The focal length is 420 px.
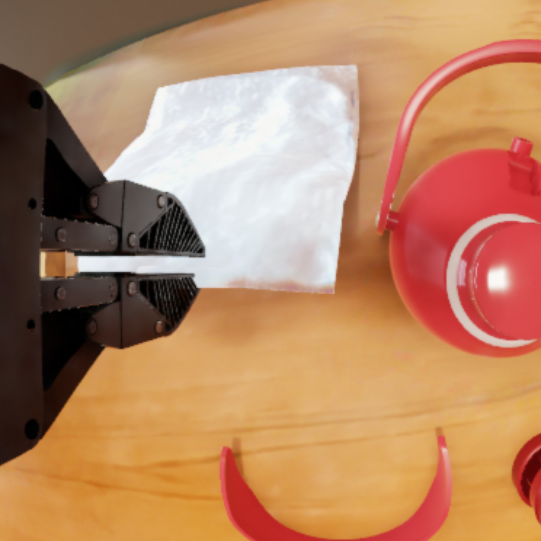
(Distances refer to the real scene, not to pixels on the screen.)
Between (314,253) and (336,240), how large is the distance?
1.2cm

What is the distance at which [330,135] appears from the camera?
0.243 m

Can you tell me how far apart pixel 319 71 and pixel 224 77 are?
7.0 cm

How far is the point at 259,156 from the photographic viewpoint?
0.226 meters

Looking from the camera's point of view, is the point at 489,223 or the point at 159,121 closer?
the point at 489,223

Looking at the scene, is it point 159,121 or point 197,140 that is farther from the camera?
point 159,121

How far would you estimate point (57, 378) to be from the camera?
4.23 inches

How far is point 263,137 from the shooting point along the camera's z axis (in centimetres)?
24.7

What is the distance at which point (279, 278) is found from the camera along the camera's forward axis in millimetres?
191

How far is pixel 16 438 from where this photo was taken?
0.070 metres

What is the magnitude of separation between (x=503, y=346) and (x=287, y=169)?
0.141 metres

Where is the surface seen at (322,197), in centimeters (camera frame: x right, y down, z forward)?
(2.3, -3.4, 19.1)

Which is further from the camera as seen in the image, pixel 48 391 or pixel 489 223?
pixel 489 223

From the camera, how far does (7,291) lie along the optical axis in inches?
2.81

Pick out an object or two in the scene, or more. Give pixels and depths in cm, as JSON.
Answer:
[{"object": "red rounded container", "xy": [450, 221], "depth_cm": 19.6}]

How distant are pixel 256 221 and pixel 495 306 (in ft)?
0.368

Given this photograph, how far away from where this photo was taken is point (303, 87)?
0.878 ft

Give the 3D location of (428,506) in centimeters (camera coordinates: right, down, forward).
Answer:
(10.5, 16.3, 24.2)
